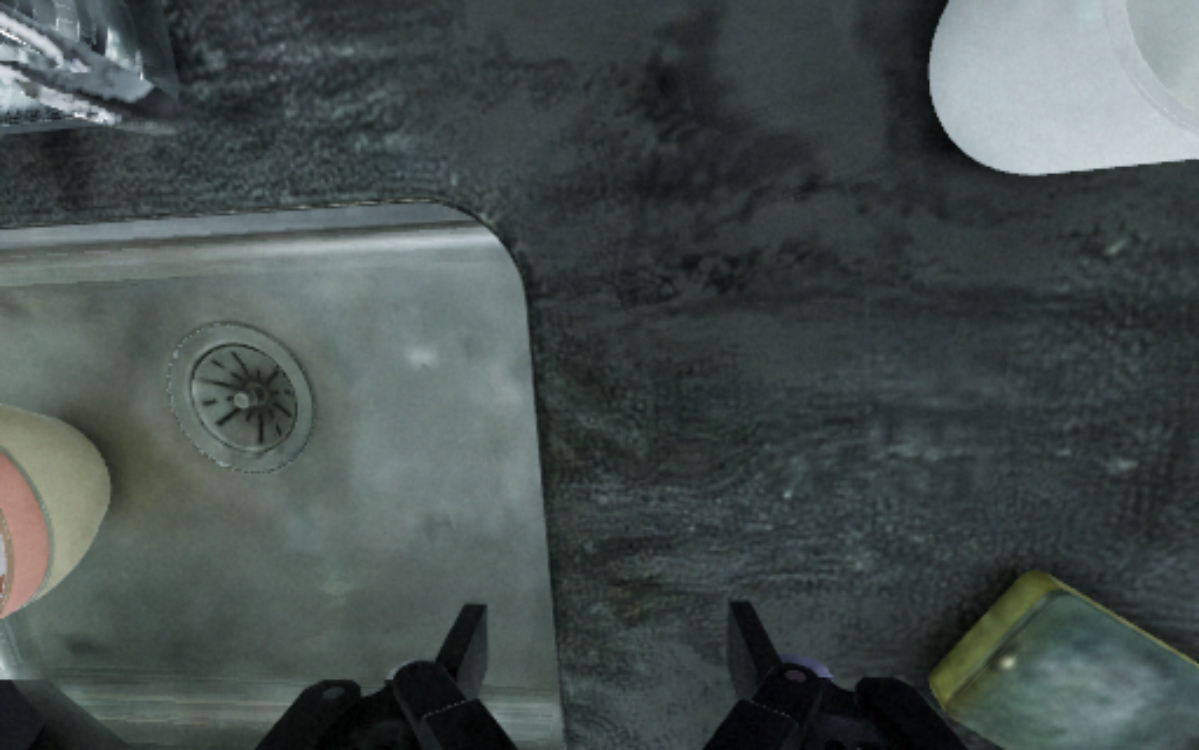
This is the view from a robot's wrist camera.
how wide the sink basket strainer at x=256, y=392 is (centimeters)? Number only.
8.4
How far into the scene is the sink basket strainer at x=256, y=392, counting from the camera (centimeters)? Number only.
44.2
